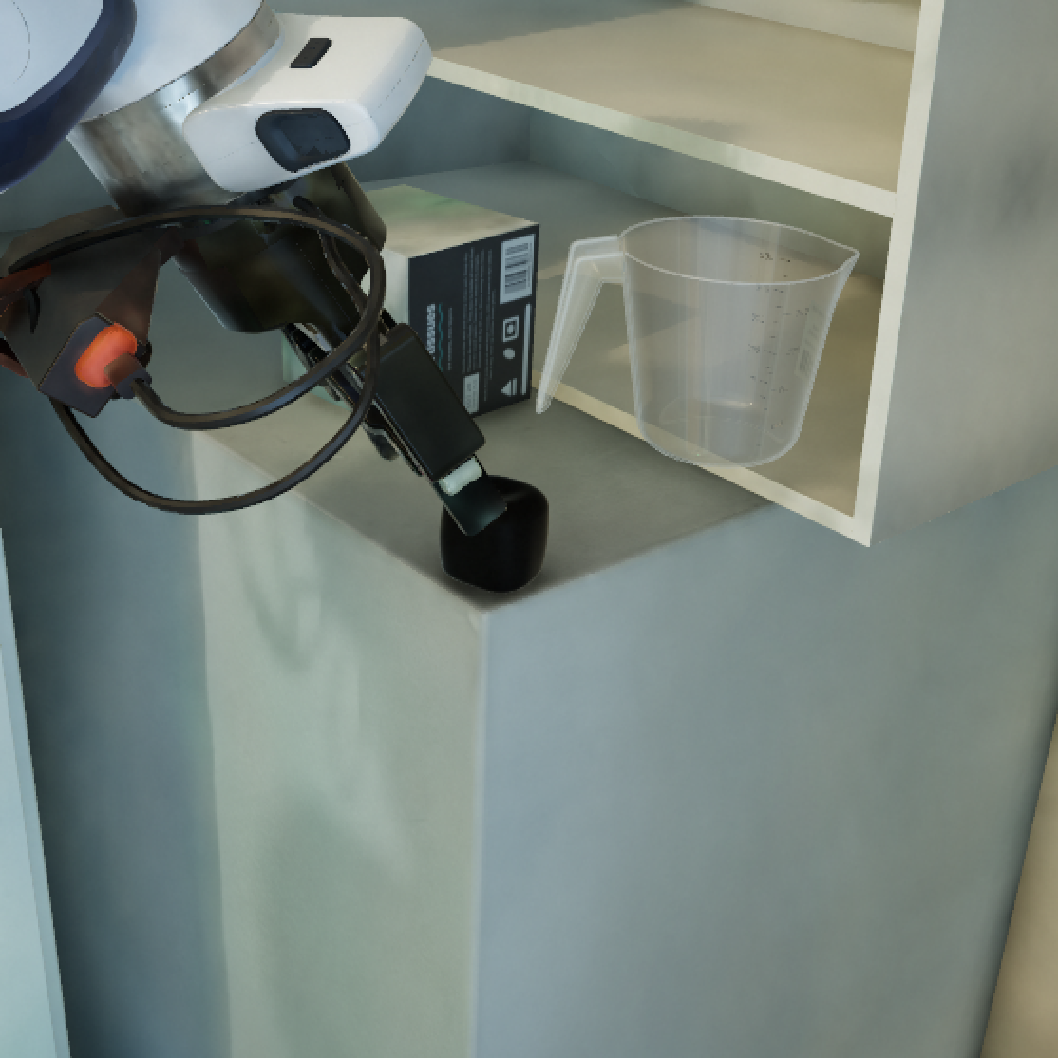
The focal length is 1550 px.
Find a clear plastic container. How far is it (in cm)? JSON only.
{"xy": [732, 335], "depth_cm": 84.8}
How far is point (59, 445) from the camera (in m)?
1.067
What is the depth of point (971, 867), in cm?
128.9
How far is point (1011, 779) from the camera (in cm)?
128.3
